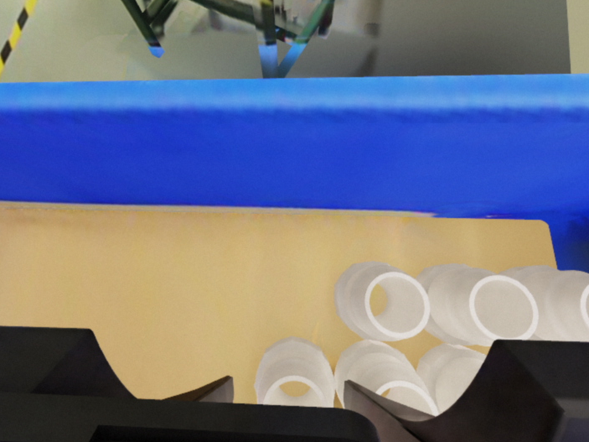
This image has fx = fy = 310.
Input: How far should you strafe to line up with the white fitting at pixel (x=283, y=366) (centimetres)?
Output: left: 0.2 centimetres
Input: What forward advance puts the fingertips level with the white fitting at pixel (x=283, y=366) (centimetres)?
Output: ~1.2 centimetres
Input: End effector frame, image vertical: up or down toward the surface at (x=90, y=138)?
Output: up
